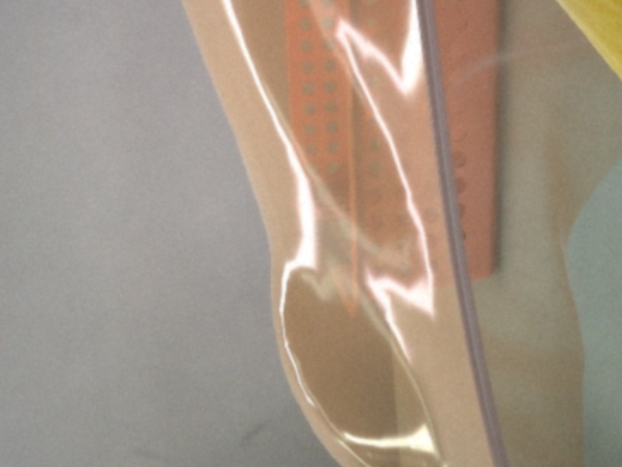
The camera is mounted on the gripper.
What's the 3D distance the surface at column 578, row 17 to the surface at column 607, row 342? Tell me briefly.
The surface at column 578, row 17 and the surface at column 607, row 342 are 235 millimetres apart.
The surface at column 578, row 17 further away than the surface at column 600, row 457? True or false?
False
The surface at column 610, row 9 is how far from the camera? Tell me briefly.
The surface at column 610, row 9 has a depth from the camera of 223 millimetres.
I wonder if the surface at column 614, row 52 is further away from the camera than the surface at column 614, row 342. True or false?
False
